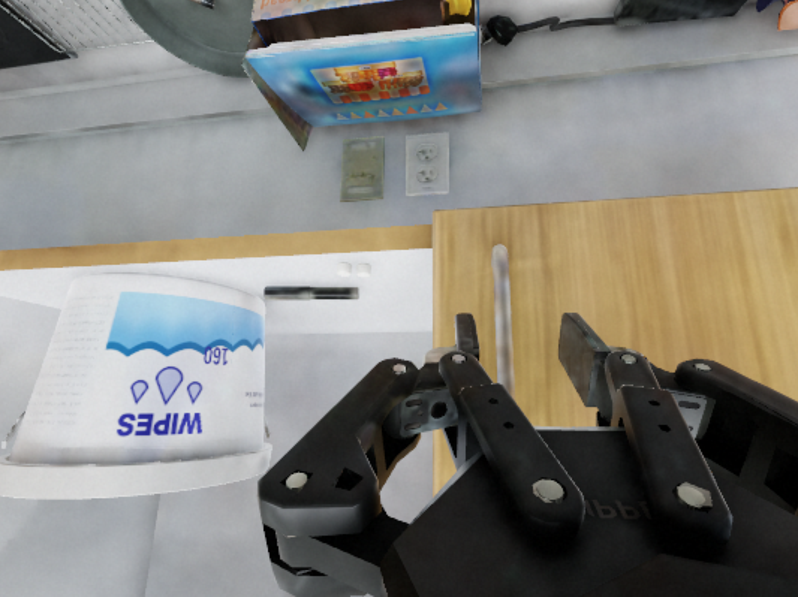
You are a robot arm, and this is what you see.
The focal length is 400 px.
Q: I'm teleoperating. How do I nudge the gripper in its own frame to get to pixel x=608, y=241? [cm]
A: In the end effector's own frame, reaching pixel x=608, y=241 takes a move of 6.2 centimeters to the right, 2.4 centimeters up and 7.1 centimeters forward.
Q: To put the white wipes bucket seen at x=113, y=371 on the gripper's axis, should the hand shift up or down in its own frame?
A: To aim directly at the white wipes bucket seen at x=113, y=371, the end effector must shift, in its own frame, down.
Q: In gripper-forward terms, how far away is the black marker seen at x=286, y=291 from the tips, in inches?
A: About 6.3 inches along the axis.
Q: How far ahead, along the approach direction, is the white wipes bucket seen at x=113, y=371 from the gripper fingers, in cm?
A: 8.2 centimeters ahead.
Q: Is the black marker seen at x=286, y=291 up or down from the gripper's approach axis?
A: To aim directly at the black marker seen at x=286, y=291, the end effector must shift, in its own frame, down.
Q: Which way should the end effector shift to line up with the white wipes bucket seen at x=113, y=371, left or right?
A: Left!
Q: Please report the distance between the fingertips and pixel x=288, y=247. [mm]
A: About 180 millimeters straight-line.
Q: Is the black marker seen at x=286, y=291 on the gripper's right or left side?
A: left
